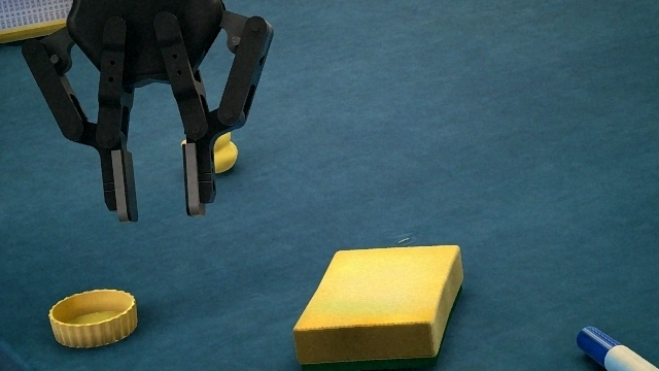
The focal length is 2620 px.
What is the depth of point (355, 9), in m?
1.89
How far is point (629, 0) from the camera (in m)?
1.82
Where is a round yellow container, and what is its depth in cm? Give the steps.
Pixel: (76, 319)
Endpoints: (51, 326), (136, 311)
Size in the image = √((136 − 51)² + (326 − 311)²) = 86 px
Physical size ≈ 4.6 cm
Distance = focal length × physical size ÷ size in the image = 2620 × 4.6 ÷ 86 = 140.1 cm
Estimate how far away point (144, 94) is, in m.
1.77
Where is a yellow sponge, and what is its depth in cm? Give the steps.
Pixel: (392, 321)
Endpoints: (302, 312), (456, 305)
Size in the image = √((456 − 302)² + (312 − 305)²) = 154 px
Physical size ≈ 8.3 cm
Distance = focal length × physical size ÷ size in the image = 2620 × 8.3 ÷ 154 = 141.2 cm
